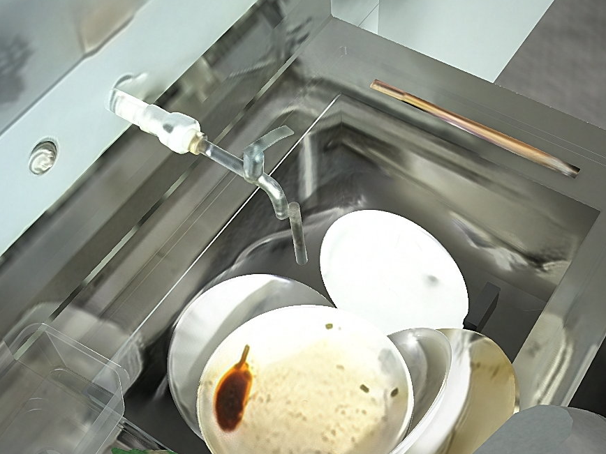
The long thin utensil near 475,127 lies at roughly 133cm from the camera.
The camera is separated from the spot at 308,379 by 114cm.
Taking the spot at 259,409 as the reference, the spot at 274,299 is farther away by 17cm.
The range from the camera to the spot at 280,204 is 105cm.
